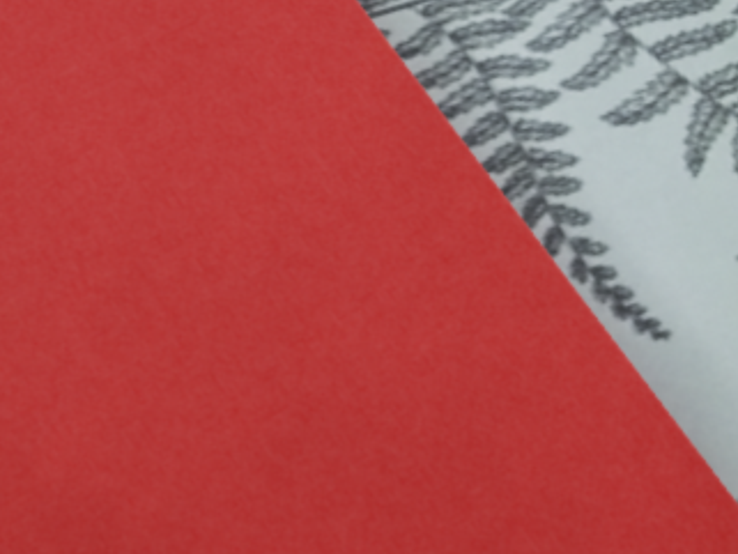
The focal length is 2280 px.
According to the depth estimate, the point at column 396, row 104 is 0.250 meters from the camera.
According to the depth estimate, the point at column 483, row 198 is 0.247 meters from the camera.
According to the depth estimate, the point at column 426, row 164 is 0.247 meters from the camera.
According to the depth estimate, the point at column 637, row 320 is 0.246 meters from the camera.
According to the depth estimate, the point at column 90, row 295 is 0.235 meters from the camera.
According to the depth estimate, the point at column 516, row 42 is 0.261 meters from the camera.
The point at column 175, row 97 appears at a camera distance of 0.247 meters.
